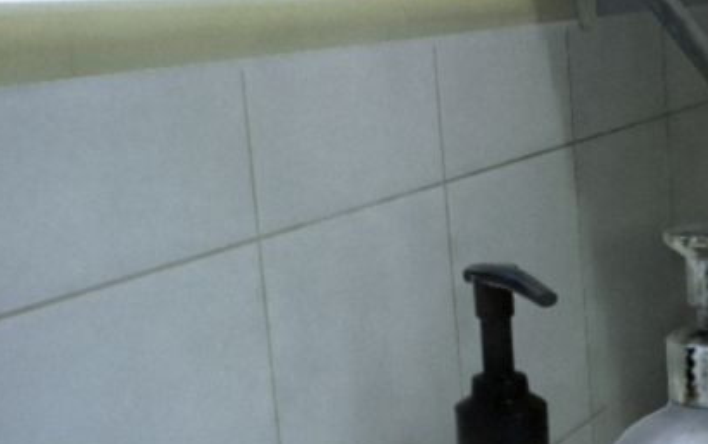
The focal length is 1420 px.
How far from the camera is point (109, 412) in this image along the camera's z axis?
32.0cm

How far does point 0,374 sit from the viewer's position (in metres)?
0.291

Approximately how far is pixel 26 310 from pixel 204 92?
0.080 metres

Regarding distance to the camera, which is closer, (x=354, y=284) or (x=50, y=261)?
(x=50, y=261)

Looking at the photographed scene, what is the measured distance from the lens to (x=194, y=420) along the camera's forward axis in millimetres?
347

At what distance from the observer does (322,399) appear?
396 millimetres

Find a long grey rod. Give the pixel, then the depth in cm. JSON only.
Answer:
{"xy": [679, 26], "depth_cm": 60.2}

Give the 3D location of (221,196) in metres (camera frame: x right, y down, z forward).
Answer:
(-0.033, -0.007, 0.357)

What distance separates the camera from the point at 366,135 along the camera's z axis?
1.371ft

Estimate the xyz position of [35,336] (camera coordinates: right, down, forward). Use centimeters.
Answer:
(-6.8, 2.4, 30.0)

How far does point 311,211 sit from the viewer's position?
392mm

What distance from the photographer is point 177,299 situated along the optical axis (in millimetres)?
341

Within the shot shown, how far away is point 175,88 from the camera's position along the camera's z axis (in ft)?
1.119

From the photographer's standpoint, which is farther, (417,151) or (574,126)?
(574,126)

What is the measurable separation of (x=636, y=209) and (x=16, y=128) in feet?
1.202

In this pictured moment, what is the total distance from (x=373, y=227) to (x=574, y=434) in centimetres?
17.2

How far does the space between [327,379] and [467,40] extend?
13.6 centimetres

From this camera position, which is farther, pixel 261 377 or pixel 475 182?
pixel 475 182
